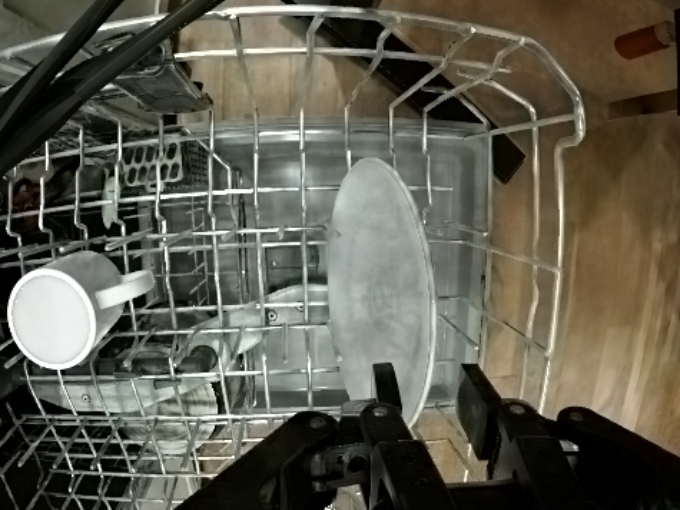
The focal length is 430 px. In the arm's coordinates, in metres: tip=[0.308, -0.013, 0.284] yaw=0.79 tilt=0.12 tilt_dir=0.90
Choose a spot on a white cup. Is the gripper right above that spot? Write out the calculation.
White cup: pixel (62, 333)
Where the gripper would land: (357, 283)
Error right in the picture ≈ -0.237 m
Error up in the picture ≈ -0.024 m
Picture right, in the arm's axes = (cos(yaw), sin(yaw)) = (cos(0.79), sin(0.79)) = (0.704, 0.710)
Picture up, in the arm's axes = (-sin(yaw), cos(yaw)) = (-0.710, 0.704)
Move = error right × picture right + error up × picture up = -0.237 × (0.704, 0.710) + (-0.024) × (-0.710, 0.704) = (-0.150, -0.185) m
New position = tip + move = (0.308, -0.013) + (-0.150, -0.185) = (0.158, -0.198) m
Length of the move = √((-0.150)² + (-0.185)²) = 0.238 m
Lined up (within 0.02 m)? 0.238 ≥ 0.02, so no
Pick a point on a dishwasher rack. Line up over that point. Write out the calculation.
Dishwasher rack: pixel (82, 391)
Where the gripper would land: (357, 283)
Error right in the picture ≈ -0.300 m
Error up in the picture ≈ -0.132 m
Picture right, in the arm's axes = (cos(yaw), sin(yaw)) = (cos(0.79), sin(0.79)) = (0.704, 0.710)
Picture up, in the arm's axes = (-sin(yaw), cos(yaw)) = (-0.710, 0.704)
Move = error right × picture right + error up × picture up = -0.300 × (0.704, 0.710) + (-0.132) × (-0.710, 0.704) = (-0.117, -0.306) m
New position = tip + move = (0.308, -0.013) + (-0.117, -0.306) = (0.191, -0.319) m
Length of the move = √((-0.117)² + (-0.306)²) = 0.328 m
Lined up to begin with (within 0.02 m)? 0.328 ≥ 0.02, so no
